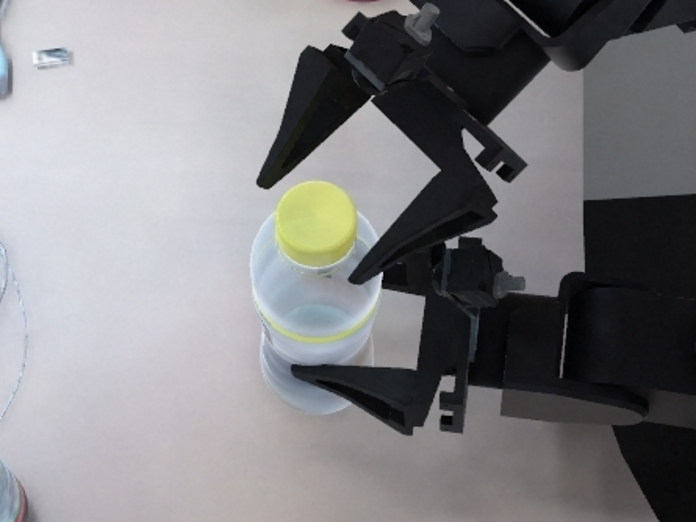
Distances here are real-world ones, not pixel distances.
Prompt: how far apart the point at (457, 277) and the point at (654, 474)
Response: 0.759 m

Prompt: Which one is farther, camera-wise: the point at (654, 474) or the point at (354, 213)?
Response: The point at (654, 474)

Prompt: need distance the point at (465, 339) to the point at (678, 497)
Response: 0.699 m

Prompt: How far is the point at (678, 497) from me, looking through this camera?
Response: 1.454 m

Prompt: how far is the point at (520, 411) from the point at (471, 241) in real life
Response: 0.102 m

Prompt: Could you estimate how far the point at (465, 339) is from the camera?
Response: 0.827 m

